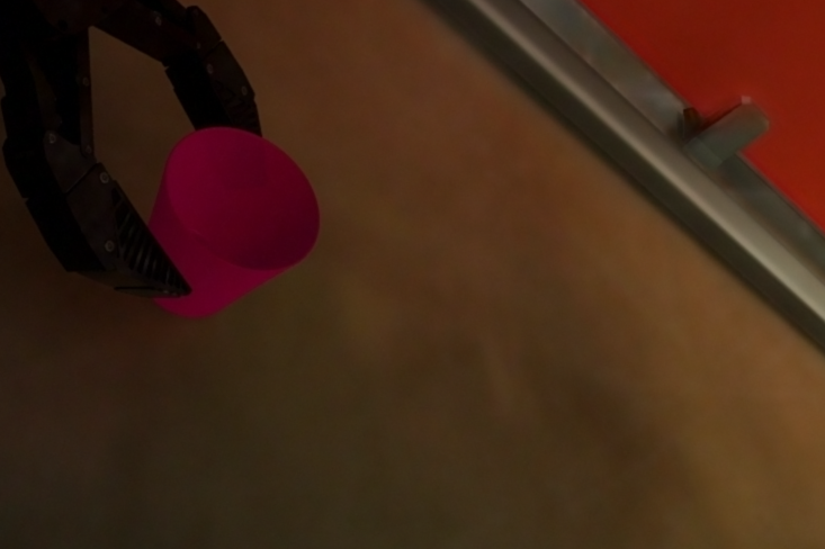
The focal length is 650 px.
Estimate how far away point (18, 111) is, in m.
0.244
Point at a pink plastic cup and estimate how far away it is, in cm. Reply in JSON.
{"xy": [217, 243], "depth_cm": 38.7}
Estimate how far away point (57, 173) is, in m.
0.246
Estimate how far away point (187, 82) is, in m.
0.330
